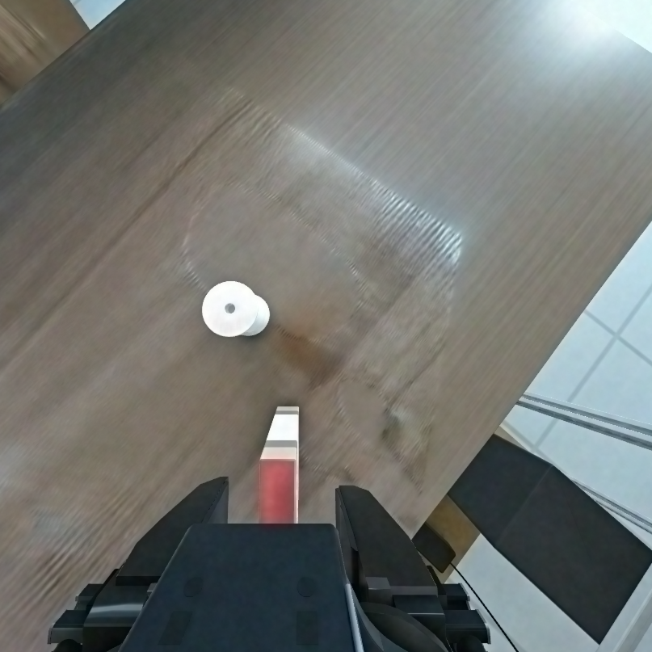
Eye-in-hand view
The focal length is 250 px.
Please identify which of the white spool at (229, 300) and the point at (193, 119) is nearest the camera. The white spool at (229, 300)
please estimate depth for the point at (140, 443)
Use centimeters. Roughly 17.0 cm
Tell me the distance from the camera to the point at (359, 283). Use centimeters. Roughly 18.8 cm
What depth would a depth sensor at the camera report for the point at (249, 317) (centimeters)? Roughly 13.0 cm
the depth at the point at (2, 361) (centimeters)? Roughly 15.8 cm
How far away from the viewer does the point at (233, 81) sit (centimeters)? Roughly 17.7 cm
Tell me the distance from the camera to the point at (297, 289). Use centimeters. Roughly 18.2 cm
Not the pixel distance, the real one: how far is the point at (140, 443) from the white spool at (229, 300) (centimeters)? Roughly 12.7 cm
